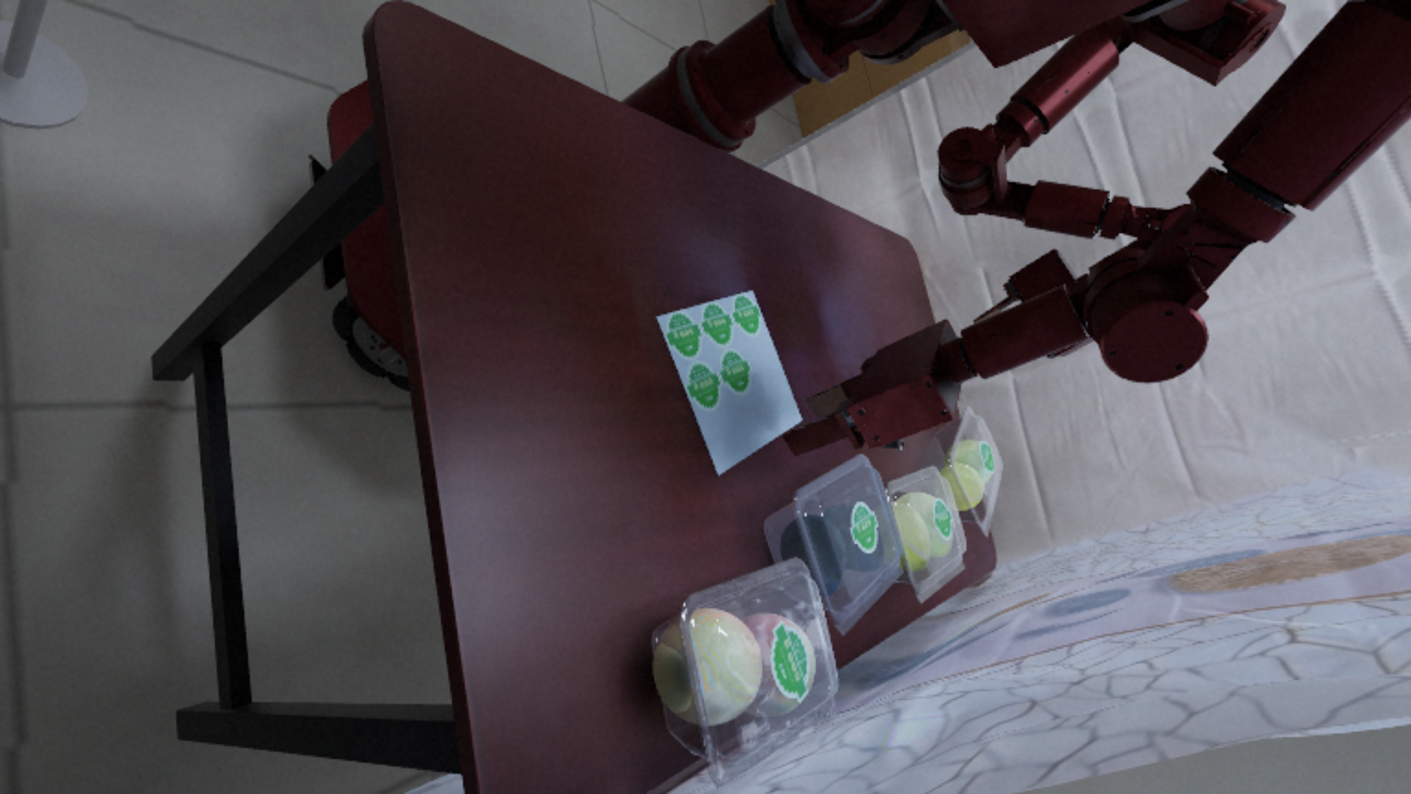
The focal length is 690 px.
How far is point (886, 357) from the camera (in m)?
0.644
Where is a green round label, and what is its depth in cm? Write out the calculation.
Pixel: (792, 660)
Edges: (790, 627), (790, 697)
Apparent size = 697 - 627 = 70 px
Physical size: about 5.0 cm
Depth = focal length * physical size / apparent size = 690 * 5.0 / 70 = 49.3 cm
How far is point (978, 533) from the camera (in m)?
1.135
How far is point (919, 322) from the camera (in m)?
1.185
